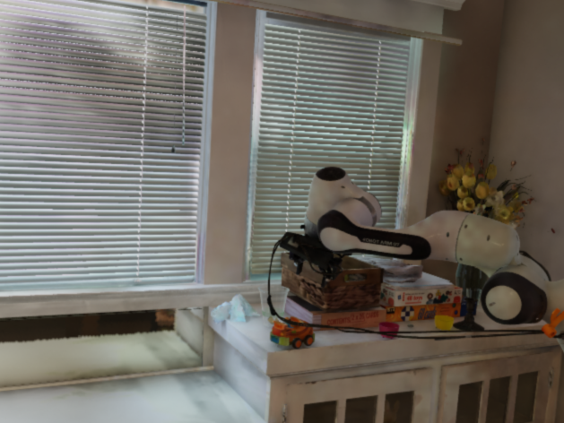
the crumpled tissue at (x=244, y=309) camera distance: 1.92 m
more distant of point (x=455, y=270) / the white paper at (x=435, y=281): point (x=455, y=270)
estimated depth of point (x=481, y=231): 1.28 m
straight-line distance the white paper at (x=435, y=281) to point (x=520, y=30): 1.01 m
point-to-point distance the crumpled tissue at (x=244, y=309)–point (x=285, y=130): 0.60 m
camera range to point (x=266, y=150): 2.04 m
